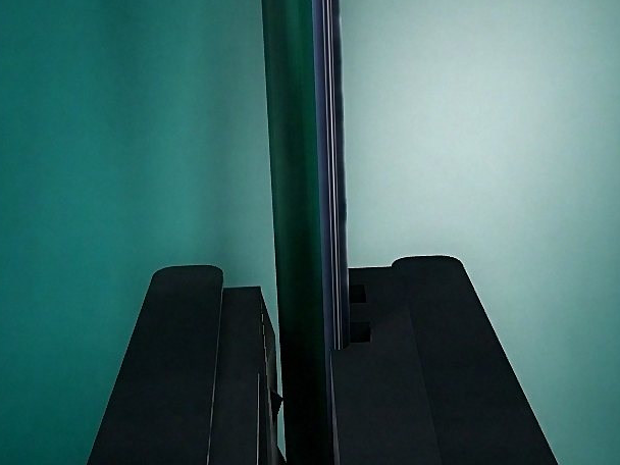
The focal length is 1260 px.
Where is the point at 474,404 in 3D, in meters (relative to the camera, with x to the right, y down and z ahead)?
(0.007, 0.007, 0.054)

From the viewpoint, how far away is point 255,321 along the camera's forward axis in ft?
0.205

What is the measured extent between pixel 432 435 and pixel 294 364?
16 millimetres

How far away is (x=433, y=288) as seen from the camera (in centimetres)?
6.4

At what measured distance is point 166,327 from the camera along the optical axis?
0.201 feet

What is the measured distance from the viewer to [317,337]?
63 millimetres

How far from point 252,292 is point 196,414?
13mm

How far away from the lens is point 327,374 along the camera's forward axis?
0.059 meters

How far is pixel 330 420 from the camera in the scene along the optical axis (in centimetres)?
6.0

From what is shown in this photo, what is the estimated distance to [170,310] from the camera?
63mm

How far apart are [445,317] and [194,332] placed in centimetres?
1.2

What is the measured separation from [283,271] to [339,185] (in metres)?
0.010

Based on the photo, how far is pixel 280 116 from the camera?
0.199 feet

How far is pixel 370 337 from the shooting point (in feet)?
0.198

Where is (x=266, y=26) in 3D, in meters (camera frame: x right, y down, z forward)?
(-0.002, -0.010, 0.059)

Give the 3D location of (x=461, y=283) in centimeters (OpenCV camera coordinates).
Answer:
(0.8, 0.3, 6.4)
